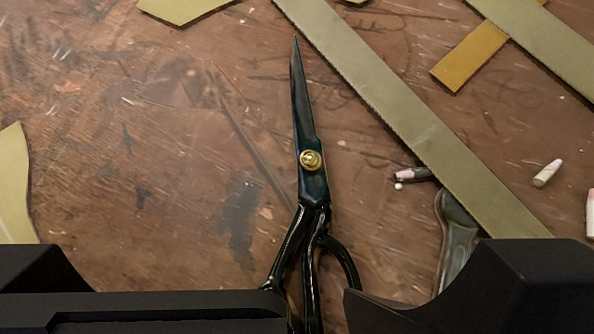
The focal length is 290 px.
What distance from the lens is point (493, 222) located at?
0.704 feet

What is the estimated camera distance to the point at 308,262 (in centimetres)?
19.8

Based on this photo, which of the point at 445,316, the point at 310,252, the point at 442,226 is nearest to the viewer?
the point at 445,316

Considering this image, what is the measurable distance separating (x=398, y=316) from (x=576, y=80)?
30.5 cm

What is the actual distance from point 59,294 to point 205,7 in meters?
0.289

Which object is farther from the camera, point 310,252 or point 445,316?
point 310,252

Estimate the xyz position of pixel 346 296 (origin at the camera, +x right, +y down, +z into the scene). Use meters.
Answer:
(0.025, 0.065, 0.147)

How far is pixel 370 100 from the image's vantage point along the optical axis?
0.797 ft

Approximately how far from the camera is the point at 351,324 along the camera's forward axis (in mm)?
138

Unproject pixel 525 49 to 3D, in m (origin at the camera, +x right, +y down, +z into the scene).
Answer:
(0.212, -0.109, 0.270)

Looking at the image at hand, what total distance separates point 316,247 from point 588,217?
0.702 ft

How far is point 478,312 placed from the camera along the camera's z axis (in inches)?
2.13

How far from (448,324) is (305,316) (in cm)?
14.4

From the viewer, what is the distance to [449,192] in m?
0.225

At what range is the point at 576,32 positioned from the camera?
275mm

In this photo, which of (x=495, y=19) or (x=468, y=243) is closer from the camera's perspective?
(x=468, y=243)

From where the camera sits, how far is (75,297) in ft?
0.126
